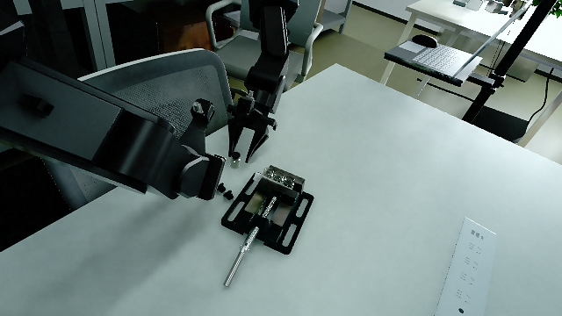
- Give the 3D distance separating the black bench vise located at (247, 220) and the laptop located at (411, 53). Answer in mm. Answer in JSON.
- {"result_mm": 883}
- Looking at this photo, what's the depth of the black bench vise located at (247, 220), in mm? Answer in JSON.
- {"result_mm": 554}
- camera distance: the computer mouse located at (422, 40) less than the light grey flat strip located at (467, 285)? Answer in JSON.
- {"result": false}
